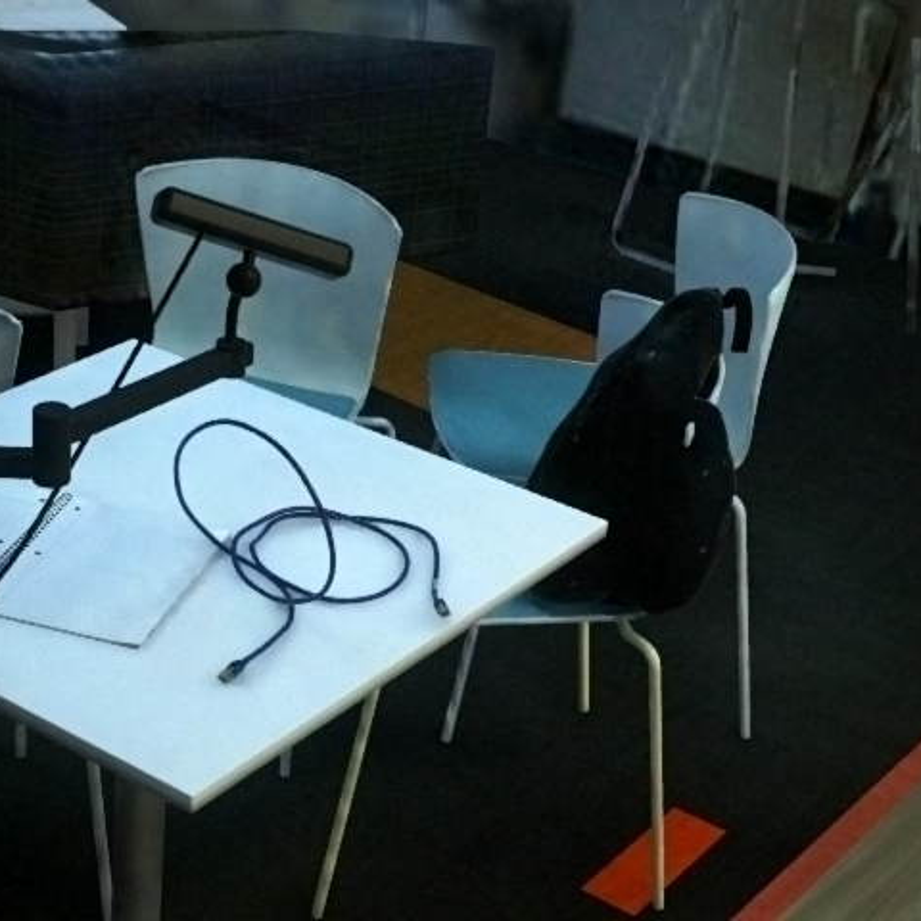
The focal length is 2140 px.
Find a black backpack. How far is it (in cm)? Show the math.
Pixel: (662, 369)
Opposite edges: (620, 604), (647, 322)
Span in pixels = √((647 - 620)² + (604 - 322)²) = 283 px
Physical span ≈ 38.3 cm
Distance from the camera = focal length × physical span / span in pixels = 2140 × 38.3 / 283 = 289.6 cm
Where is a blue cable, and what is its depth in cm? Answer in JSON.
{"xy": [323, 515], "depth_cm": 221.6}
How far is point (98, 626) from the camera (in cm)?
225.8
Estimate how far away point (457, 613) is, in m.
2.34
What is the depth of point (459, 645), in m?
3.66
